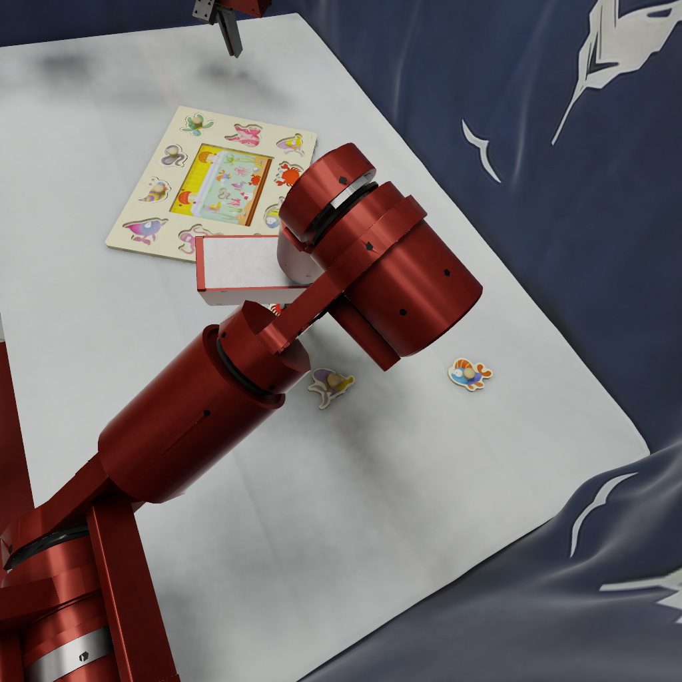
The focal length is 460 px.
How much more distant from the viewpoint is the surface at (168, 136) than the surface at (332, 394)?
17.9 centimeters

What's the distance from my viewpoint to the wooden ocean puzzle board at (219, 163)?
66.9 centimeters

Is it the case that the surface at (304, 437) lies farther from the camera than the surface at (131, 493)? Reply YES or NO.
YES

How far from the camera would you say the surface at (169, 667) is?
23.4 centimeters

